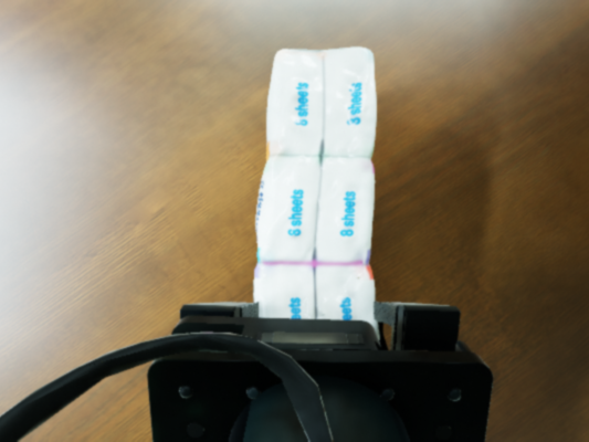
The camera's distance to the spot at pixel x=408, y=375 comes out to 11.0 cm.
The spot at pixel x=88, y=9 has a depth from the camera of 27.6 cm.
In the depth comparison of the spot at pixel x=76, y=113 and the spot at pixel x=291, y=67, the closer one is the spot at pixel x=291, y=67.
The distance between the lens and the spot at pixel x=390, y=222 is 27.4 cm.
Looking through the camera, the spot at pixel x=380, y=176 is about 27.5 cm away.
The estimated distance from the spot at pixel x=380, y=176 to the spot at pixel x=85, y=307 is 23.1 cm.
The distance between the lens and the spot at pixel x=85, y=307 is 27.2 cm.
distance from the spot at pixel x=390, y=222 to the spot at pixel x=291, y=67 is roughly 13.6 cm
